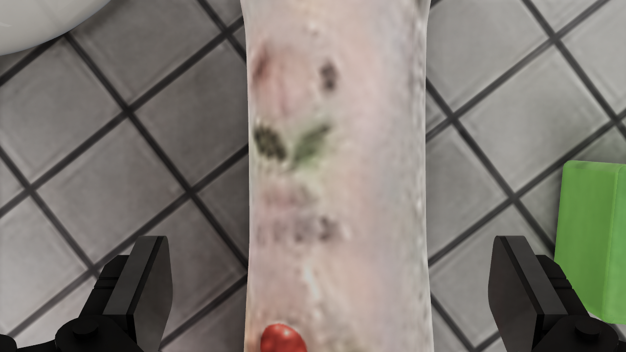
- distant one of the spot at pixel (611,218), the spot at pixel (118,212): The spot at pixel (118,212).
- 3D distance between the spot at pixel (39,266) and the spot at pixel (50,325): 2 cm.
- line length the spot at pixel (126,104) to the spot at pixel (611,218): 17 cm.
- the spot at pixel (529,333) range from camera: 15 cm.
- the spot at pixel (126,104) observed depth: 26 cm.
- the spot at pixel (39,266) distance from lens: 26 cm.
